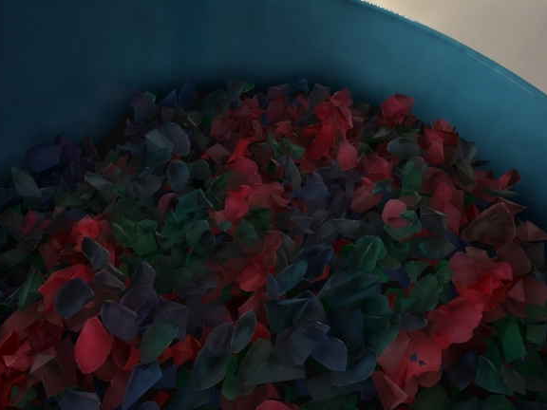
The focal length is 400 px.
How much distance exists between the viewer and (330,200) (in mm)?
91

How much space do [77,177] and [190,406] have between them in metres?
0.07

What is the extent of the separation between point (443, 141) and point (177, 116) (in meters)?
0.07

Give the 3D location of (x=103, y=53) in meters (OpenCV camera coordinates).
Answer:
(-0.048, -0.043, 0.112)

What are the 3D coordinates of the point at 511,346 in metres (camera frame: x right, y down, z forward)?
(0.046, 0.027, 0.076)

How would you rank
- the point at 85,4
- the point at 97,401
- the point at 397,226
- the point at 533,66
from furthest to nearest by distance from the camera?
the point at 533,66
the point at 85,4
the point at 397,226
the point at 97,401

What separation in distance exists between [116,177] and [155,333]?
0.05m

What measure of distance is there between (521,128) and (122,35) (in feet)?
0.39

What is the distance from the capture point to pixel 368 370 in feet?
0.23

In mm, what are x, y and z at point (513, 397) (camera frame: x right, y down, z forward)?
(48, 38, 79)

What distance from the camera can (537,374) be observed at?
0.08 meters

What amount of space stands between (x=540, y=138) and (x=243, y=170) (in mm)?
84

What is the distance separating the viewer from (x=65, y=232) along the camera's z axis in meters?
0.09

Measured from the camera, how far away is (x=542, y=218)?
4.32 inches

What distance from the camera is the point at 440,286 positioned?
0.262 ft

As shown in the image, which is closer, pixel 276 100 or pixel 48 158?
pixel 48 158

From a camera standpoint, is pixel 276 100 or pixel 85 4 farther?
pixel 276 100

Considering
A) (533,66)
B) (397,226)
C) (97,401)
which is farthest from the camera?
(533,66)

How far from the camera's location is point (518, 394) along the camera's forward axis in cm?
7.9

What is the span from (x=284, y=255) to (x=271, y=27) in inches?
3.27

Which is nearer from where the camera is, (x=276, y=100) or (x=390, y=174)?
(x=390, y=174)

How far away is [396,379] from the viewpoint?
7.9cm

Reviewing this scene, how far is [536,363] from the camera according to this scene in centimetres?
8.2
